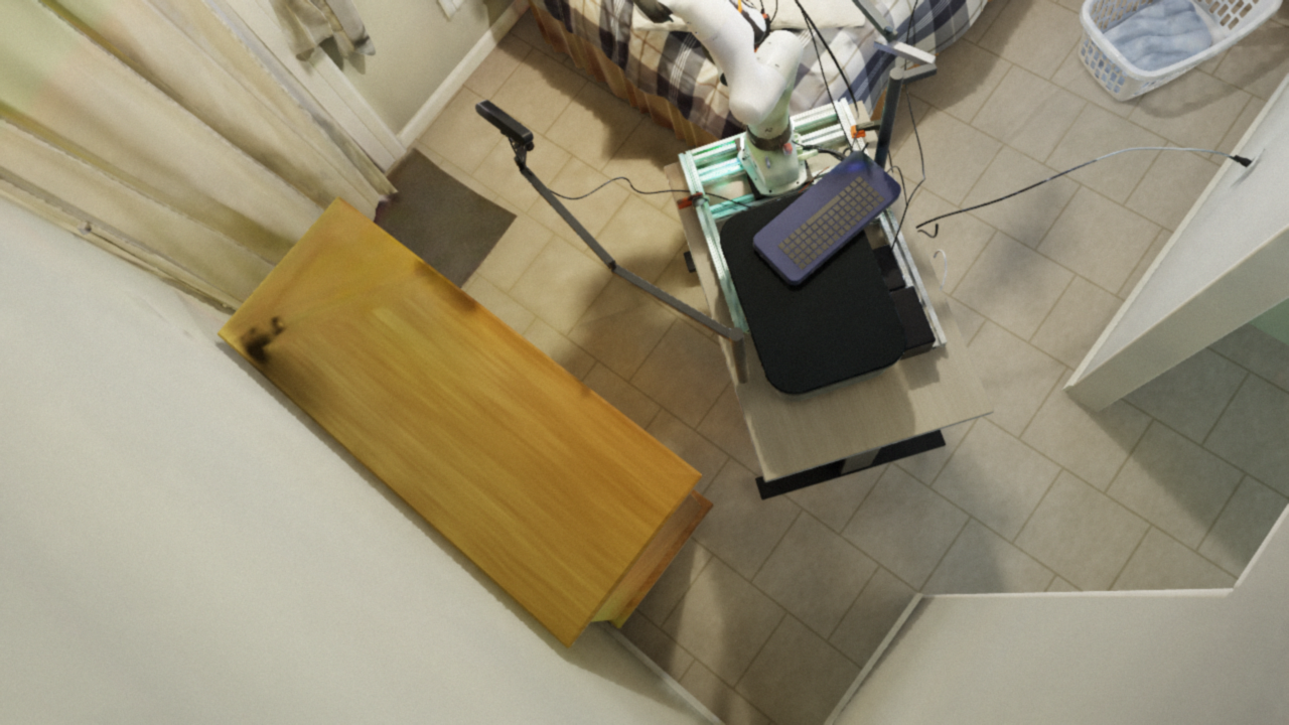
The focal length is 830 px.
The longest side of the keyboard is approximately 0.38 m.
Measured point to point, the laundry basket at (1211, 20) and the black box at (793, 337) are 2.33 m apart.
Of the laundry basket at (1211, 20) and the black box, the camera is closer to the black box.
